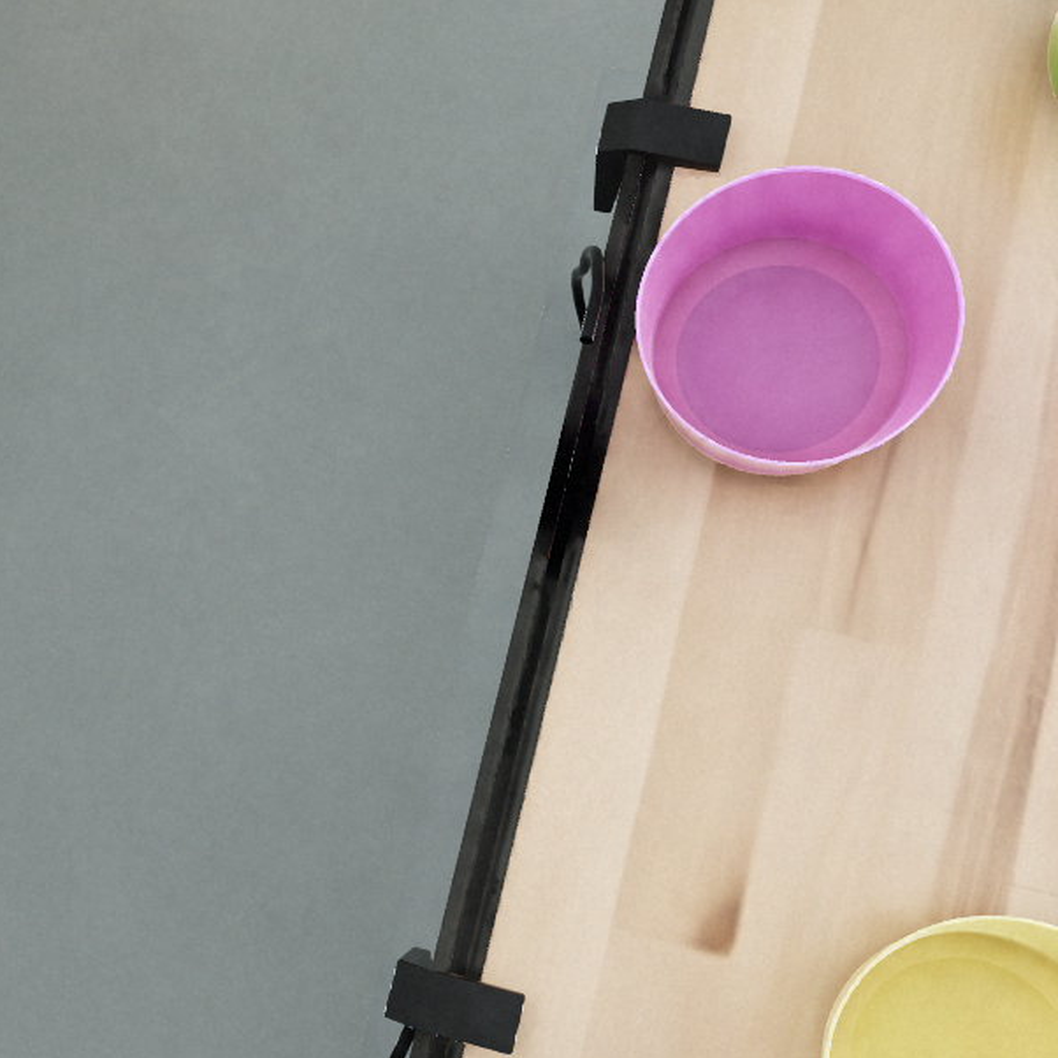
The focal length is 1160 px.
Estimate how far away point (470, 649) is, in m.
1.341
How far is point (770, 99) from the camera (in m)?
0.493
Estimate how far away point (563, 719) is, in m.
0.472
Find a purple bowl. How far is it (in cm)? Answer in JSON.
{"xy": [840, 341], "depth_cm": 47.2}
